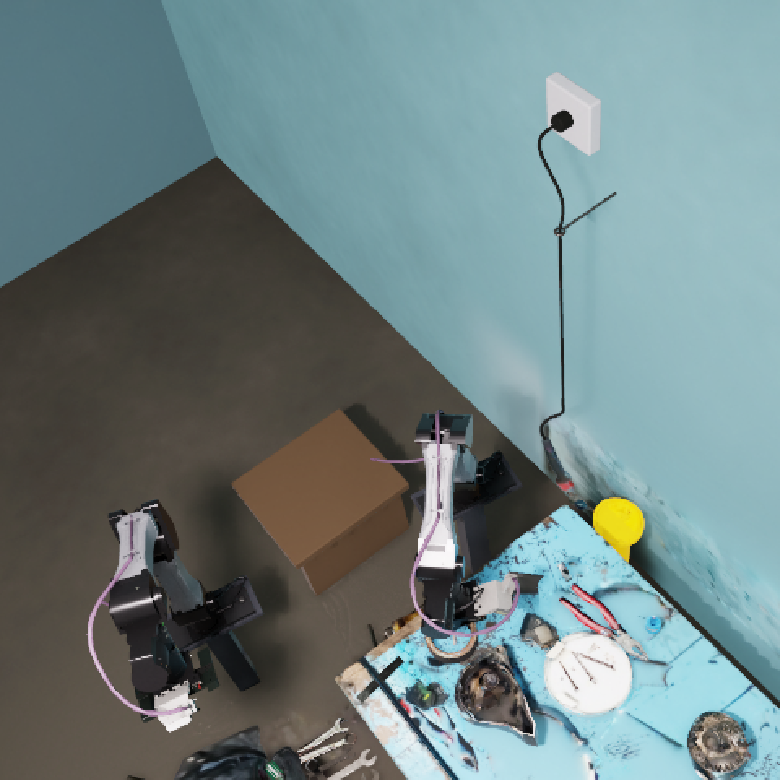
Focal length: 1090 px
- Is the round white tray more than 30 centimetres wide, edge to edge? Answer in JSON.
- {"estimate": false}
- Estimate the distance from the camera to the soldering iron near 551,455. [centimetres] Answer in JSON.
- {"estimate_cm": 229}
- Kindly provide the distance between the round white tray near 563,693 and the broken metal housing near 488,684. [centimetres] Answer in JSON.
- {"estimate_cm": 19}
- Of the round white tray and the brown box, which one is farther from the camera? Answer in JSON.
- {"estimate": "brown box"}
